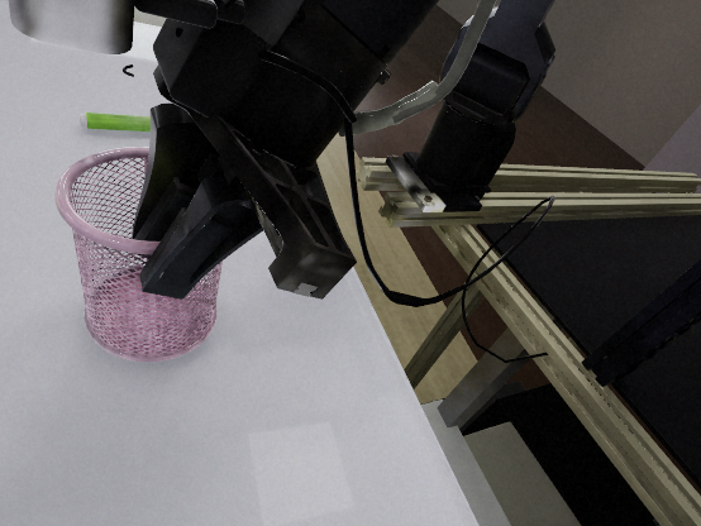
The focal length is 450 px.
deeper of the spot at pixel (659,416) and the pink pen holder near (157,349) - The spot at pixel (659,416).
measured depth of the green marker near (91,119) - 16.2 inches.
the spot at pixel (286,71) depth value - 5.8 inches.
